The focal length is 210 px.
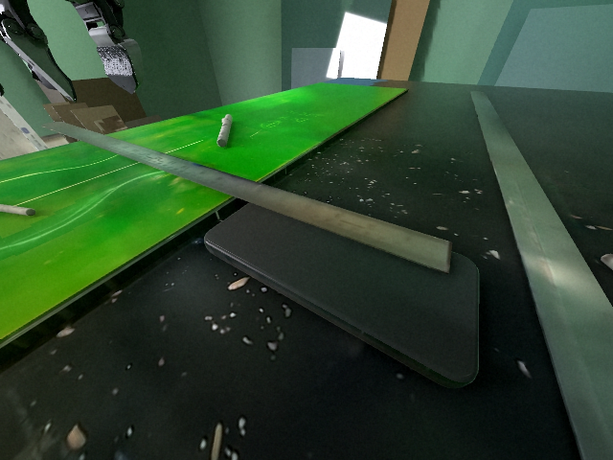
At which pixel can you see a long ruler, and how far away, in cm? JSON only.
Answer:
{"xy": [577, 367], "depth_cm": 9.3}

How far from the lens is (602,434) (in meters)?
0.08

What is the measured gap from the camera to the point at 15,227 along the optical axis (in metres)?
0.16

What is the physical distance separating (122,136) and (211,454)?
0.41 metres

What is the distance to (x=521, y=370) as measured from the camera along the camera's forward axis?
0.09 m

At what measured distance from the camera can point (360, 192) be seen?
0.21 m

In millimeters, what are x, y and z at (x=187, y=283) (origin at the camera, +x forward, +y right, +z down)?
(130, -74, 33)

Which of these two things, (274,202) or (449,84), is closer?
(274,202)

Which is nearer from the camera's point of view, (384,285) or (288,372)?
(288,372)

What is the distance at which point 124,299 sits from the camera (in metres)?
0.12

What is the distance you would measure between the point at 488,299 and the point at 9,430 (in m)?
0.22

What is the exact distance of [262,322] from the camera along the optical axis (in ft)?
0.36

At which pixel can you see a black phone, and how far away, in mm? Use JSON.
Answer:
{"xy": [438, 331], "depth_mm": 96}

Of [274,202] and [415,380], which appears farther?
[274,202]

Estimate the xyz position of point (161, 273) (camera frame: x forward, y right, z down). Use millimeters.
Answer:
(136, -94, 28)

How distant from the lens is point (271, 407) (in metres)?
0.09

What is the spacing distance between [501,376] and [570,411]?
0.02 m

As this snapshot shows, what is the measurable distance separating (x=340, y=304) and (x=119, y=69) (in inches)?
12.47

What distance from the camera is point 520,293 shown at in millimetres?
123
